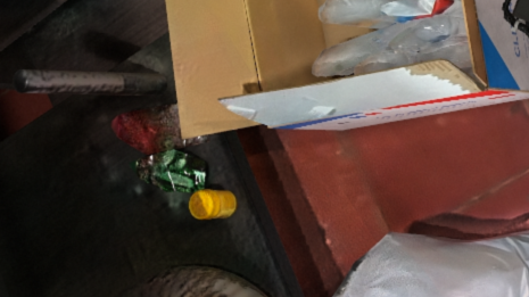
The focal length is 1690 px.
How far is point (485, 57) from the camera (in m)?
2.320
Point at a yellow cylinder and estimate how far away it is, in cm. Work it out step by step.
Position in the image: (201, 203)
Endpoints: (189, 204), (237, 204)
Size in pixels = 237 - 189 = 48 px
Physical size: about 7.6 cm
Distance from the camera = focal length * physical size / size in pixels = 1690 * 7.6 / 48 = 267.6 cm
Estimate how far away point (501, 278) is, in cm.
233.7
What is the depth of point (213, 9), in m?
2.537
